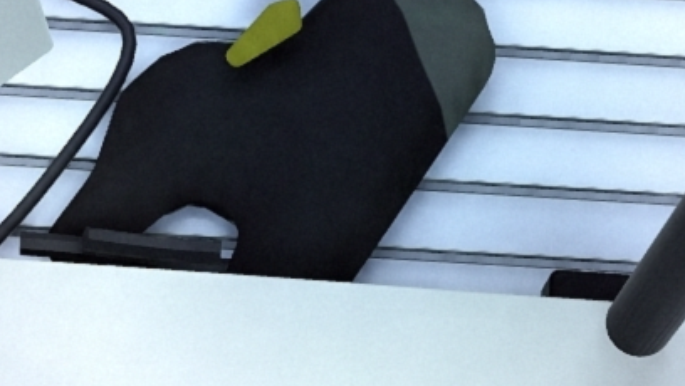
1. Estimate the distance between the camera and the spot at pixel x=71, y=126. Use m.
approx. 1.41 meters
2. Does the spot at pixel x=633, y=316 lie beyond 2.6 meters of the camera? Return a boolean.
false
3. Give the depth of the spot at pixel x=472, y=366 relative to the camera. Use m.
approx. 1.29 meters
4. What's the distance to the spot at pixel x=650, y=163 from the camera position (m)?
approx. 1.43 meters
5. Estimate the camera's range to the spot at pixel x=271, y=344. Use m.
approx. 1.29 meters
6. Using depth, how far is the spot at pixel x=633, y=316 from the spot at pixel x=472, y=366 (m)?
approx. 0.07 meters
7. What distance separates the spot at pixel x=548, y=130 from the camera (m)?
approx. 1.43 meters
